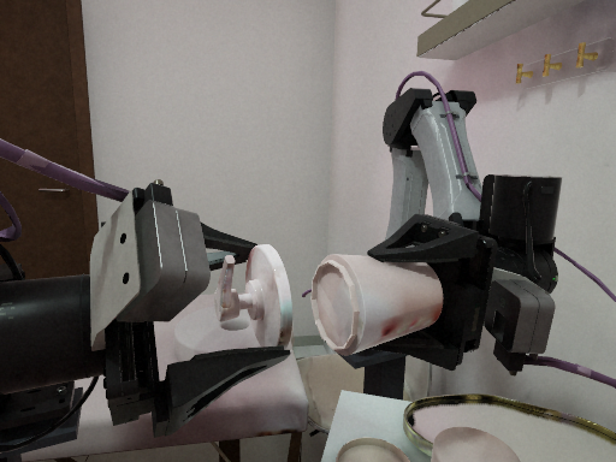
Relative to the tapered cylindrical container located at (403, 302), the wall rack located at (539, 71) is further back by 41.4 cm.
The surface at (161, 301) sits 15.7 cm from the camera.
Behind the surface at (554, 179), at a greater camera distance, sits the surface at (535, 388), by 37.1 cm.
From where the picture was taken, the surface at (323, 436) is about 171.6 cm away.
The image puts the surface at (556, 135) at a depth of 66.1 cm.
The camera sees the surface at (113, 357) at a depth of 18.0 cm.
